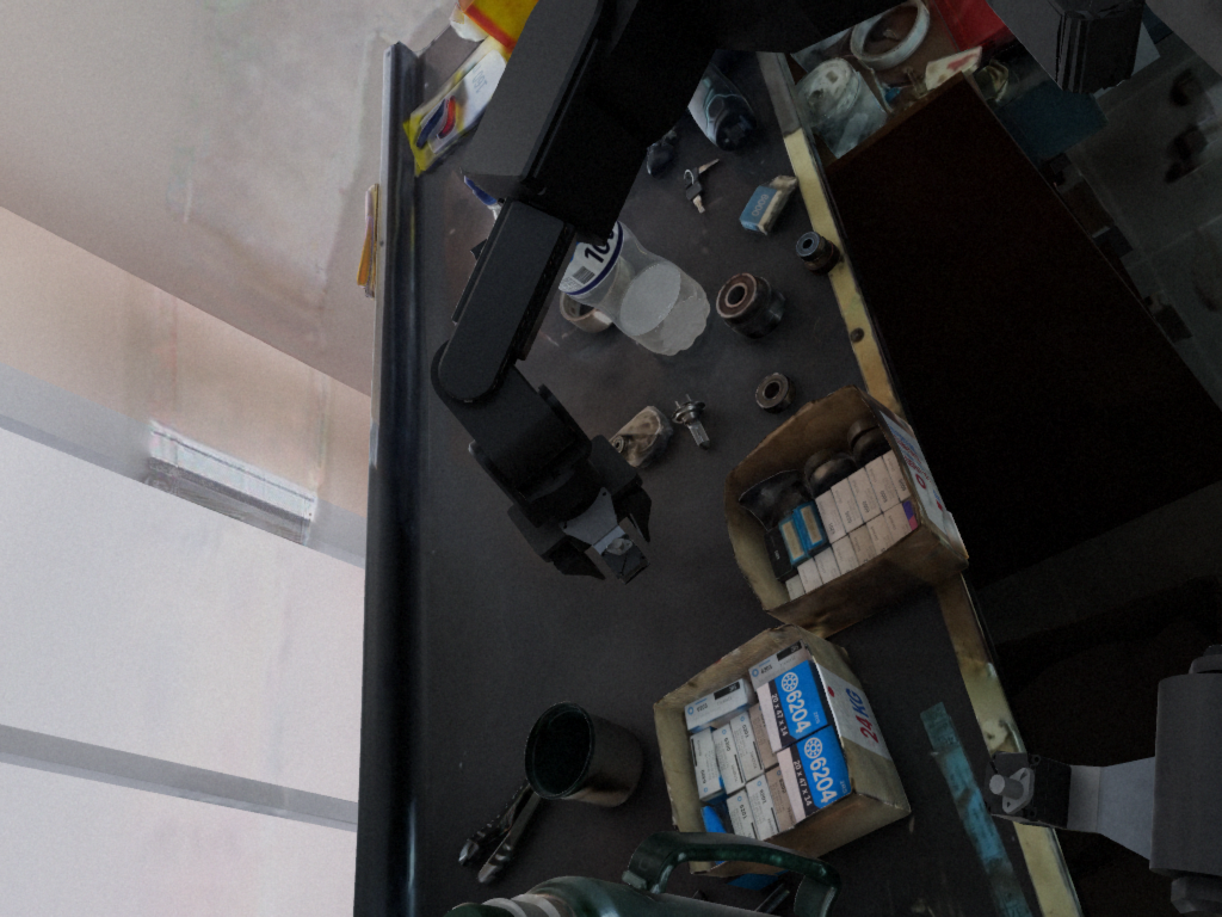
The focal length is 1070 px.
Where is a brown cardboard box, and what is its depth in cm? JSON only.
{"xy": [838, 605], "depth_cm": 75.9}
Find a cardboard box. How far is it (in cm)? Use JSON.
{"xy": [816, 834], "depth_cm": 69.5}
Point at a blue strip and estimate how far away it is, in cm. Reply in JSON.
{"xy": [943, 738], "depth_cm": 70.9}
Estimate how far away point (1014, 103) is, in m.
1.139
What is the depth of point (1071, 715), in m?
1.252
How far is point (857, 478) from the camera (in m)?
0.788
